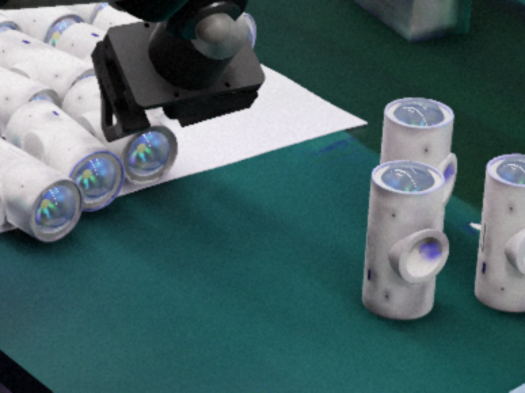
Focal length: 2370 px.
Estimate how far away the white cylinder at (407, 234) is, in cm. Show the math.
Real size ≈ 10.8 cm
Endpoints: (401, 319), (414, 161)
Apparent size = sqrt((414 - 401)^2 + (319 - 161)^2) = 159 px
Distance from the camera = focal length * real size / apparent size = 2370 * 10.8 / 159 = 161.0 cm
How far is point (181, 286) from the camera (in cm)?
160.6
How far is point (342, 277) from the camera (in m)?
1.626
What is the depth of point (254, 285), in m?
1.611
